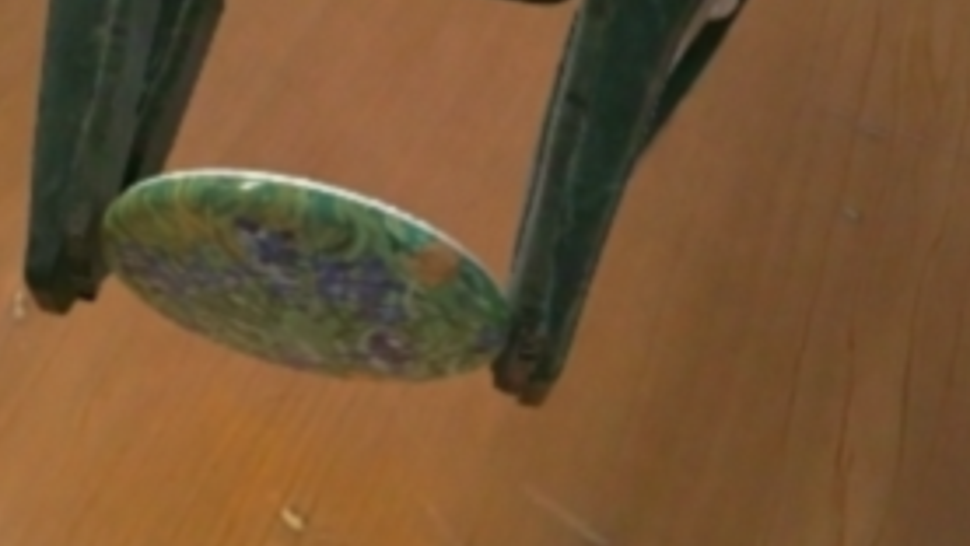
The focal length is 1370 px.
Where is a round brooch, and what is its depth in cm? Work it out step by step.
Pixel: (390, 267)
Edges: (102, 225), (510, 328)
Size in the image = √((510 − 102)² + (328 − 225)²) = 421 px
True size ≈ 4.2 cm
Depth = focal length × true size / size in the image = 1370 × 4.2 / 421 = 13.7 cm
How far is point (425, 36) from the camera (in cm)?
38.9
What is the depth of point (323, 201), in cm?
12.2
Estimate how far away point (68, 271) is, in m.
0.141
